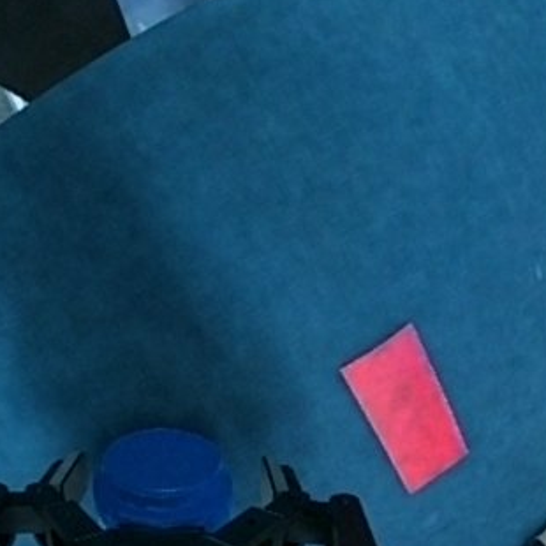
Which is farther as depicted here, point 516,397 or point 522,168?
point 516,397

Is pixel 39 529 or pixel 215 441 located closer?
pixel 39 529

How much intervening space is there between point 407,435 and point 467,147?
168mm

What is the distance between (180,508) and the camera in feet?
0.52

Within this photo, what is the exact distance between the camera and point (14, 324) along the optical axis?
0.636ft

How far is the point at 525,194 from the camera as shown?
23.5 cm

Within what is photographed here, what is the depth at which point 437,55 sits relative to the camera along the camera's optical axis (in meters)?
0.21

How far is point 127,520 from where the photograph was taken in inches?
6.05

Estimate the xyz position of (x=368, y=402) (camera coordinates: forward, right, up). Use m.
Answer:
(0.232, 0.054, -0.072)

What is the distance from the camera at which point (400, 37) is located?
0.679 ft

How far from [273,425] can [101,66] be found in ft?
0.68

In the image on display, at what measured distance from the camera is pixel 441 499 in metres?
0.26

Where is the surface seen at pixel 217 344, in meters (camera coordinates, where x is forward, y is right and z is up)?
(0.214, -0.027, -0.036)

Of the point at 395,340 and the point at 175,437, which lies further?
the point at 395,340

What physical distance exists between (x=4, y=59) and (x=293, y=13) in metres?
0.26

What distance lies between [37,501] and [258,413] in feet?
0.40

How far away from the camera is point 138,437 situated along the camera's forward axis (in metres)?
0.20
